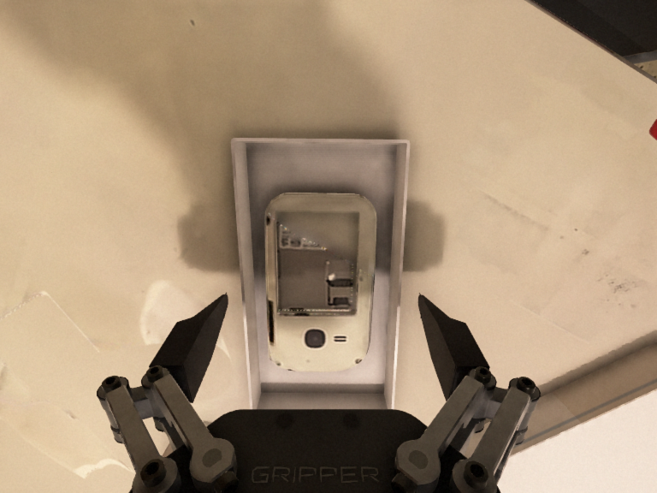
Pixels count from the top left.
How far forward must the end effector still travel before its fingertips come level with the spot at column 405, row 300 in cm? Round it.
1 cm
The spot at column 27, row 194: still ahead of the fingertips after they advance 1 cm in the direction they face?
1. Yes
2. No
1
Sideways distance, fingertips to the spot at column 405, row 300?
1. left by 5 cm
2. right by 5 cm
2
How far forward until the jaws are level with the spot at column 16, row 243 in cm? Round it.
2 cm
Where does the spot at column 27, row 194 sit, left or right, with respect to the gripper?
1. right
2. left
2
how far is the spot at column 16, row 243 off the gripper centerline, left or right?
1. right by 18 cm
2. left by 18 cm
2
